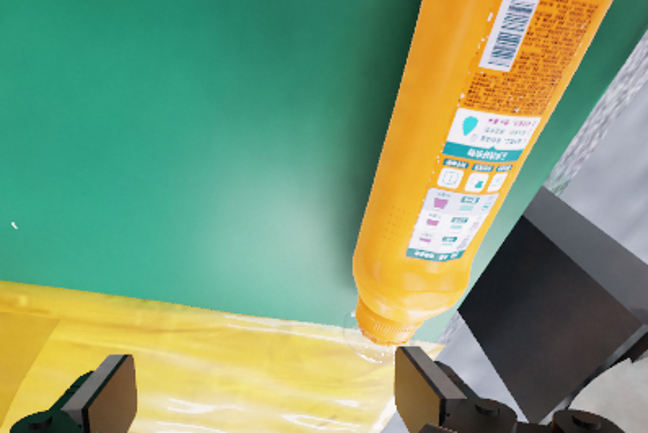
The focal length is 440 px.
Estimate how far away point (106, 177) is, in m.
0.313
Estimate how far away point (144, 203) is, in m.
0.327
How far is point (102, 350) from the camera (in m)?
0.405
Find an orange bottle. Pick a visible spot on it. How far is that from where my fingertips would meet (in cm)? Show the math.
Where the fingertips would meet: pixel (265, 370), depth ≈ 15.1 cm
Orange bottle: pixel (438, 164), depth ≈ 25.5 cm
Forward = object depth − fingertip depth = 25.5 − 15.1 = 10.4 cm
Right of the fingertips ≈ 9.9 cm
Down from the fingertips ≈ -9.2 cm
Distance = √(forward² + right² + down²) = √(10.4² + 9.9² + (-9.2)²) = 17.1 cm
